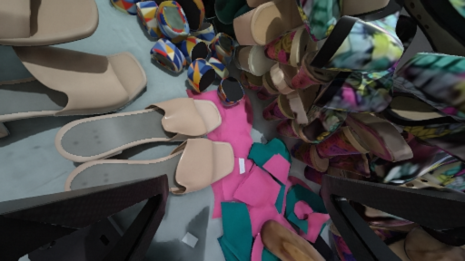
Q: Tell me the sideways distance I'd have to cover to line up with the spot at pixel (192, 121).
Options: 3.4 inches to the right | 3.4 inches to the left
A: 3.4 inches to the left
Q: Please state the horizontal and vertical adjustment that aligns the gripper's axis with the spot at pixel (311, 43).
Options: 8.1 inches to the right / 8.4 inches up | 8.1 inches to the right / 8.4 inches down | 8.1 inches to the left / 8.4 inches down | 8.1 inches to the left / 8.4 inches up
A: 8.1 inches to the right / 8.4 inches up
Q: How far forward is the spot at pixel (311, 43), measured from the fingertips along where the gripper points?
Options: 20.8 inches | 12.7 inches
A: 12.7 inches
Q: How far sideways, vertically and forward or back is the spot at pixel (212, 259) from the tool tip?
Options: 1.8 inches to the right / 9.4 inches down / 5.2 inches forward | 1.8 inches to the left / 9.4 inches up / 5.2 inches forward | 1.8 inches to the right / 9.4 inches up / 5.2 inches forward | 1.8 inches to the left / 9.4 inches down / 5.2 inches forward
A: 1.8 inches to the left / 9.4 inches down / 5.2 inches forward
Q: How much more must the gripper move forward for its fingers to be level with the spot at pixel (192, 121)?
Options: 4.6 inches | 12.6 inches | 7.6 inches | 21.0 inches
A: 7.6 inches
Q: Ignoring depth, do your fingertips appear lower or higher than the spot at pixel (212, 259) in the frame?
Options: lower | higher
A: higher
